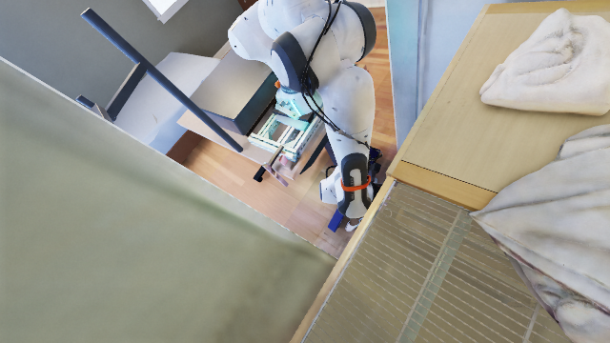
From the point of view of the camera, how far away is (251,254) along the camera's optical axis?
556mm

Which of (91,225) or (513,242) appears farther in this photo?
(513,242)

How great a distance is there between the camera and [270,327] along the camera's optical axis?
30.89 inches

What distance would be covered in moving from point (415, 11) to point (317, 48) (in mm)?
600

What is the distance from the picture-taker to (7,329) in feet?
0.86

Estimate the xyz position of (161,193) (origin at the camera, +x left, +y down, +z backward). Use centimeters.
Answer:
(21.9, 3.4, -33.9)

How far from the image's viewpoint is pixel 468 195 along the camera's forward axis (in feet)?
1.39

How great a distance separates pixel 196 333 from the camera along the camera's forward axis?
0.51 metres

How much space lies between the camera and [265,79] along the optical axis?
3.028ft

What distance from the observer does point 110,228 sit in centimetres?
30.4

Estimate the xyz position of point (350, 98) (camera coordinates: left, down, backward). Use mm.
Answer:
(-83, -133, -405)

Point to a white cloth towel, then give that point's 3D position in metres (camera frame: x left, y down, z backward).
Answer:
(544,80), at (-0.454, -0.172, -0.419)

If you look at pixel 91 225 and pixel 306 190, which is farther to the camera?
pixel 306 190

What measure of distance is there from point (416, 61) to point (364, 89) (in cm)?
67.7

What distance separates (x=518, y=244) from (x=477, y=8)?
2.417ft

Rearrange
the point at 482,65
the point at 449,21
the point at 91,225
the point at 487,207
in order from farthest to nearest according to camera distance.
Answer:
the point at 449,21, the point at 482,65, the point at 487,207, the point at 91,225

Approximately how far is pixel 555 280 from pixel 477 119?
1.055 ft

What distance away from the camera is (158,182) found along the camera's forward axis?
330mm
